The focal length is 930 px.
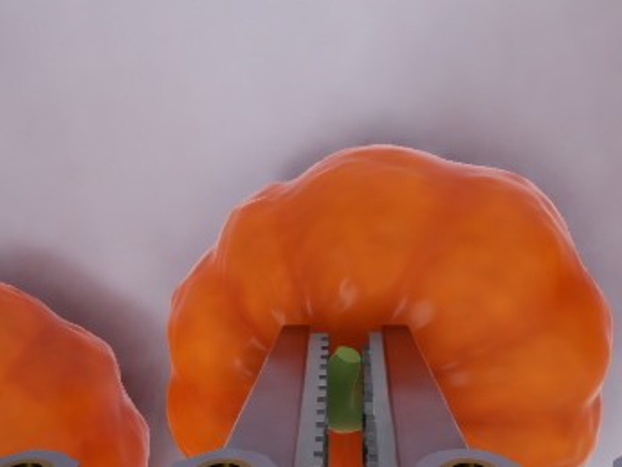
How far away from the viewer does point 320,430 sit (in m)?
0.116

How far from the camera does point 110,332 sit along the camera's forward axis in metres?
0.228

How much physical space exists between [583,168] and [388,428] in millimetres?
102

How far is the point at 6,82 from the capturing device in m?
0.212

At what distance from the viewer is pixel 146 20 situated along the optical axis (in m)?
0.203

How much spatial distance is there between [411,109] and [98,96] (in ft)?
0.229

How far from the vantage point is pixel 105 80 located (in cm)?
20.8

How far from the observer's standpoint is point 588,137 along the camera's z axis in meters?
0.195

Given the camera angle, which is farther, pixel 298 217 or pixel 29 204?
pixel 29 204

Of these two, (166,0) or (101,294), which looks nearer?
(166,0)

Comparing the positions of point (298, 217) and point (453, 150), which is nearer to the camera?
point (298, 217)

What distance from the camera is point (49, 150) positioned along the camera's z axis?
0.216 metres

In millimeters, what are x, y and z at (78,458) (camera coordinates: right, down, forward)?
(-48, 46, 190)

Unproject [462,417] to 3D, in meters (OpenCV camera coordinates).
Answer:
(0.026, 0.032, 0.160)

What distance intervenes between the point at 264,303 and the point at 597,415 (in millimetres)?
68

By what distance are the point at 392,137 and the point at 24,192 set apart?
0.087 meters

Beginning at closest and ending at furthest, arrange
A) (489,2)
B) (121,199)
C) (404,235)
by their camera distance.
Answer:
(404,235) < (489,2) < (121,199)

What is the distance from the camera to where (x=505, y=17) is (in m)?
0.190

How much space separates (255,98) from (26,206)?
0.203 ft

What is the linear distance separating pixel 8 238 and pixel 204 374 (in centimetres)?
8.6

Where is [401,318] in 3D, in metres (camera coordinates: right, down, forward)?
(0.015, 0.014, 0.155)

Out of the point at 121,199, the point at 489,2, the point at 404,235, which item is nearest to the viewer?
the point at 404,235

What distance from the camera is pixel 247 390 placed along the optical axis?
0.160 metres
